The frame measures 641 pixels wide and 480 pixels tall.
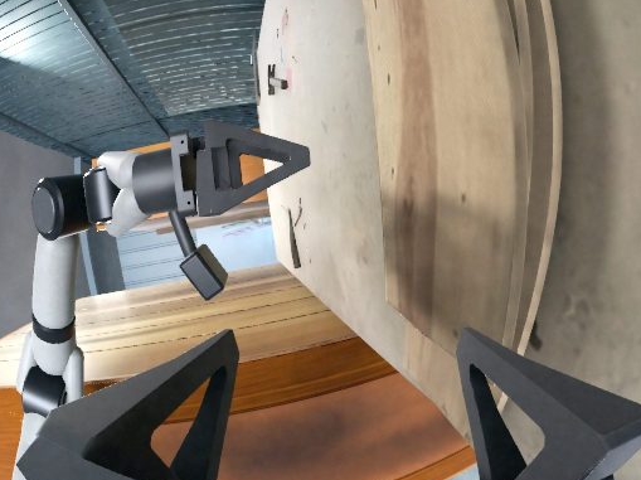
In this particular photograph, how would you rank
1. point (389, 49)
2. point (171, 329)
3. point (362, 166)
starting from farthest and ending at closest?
1. point (171, 329)
2. point (362, 166)
3. point (389, 49)

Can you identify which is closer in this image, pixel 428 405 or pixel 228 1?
pixel 428 405

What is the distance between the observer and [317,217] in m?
0.687

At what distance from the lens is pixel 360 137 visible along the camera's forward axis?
0.394 metres

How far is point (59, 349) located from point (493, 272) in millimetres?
461

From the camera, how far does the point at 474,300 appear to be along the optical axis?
6.52 inches

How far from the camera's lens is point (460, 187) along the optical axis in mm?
166

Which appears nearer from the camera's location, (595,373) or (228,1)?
(595,373)

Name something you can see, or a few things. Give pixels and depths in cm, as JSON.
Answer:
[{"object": "light wooden plank", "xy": [440, 285], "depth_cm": 20.0}]

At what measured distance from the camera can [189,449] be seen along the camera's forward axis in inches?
3.21

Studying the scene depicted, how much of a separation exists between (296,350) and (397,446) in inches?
14.24

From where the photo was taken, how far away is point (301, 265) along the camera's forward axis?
100.1cm

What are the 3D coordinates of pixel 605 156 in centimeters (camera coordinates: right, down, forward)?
(13.7, -4.4, 10.2)

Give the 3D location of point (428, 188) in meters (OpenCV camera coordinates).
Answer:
(0.072, -0.035, 0.197)

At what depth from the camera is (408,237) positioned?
0.768 feet

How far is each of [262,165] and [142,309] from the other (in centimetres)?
119.4

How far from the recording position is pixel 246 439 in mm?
505

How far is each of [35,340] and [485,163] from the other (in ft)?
1.610
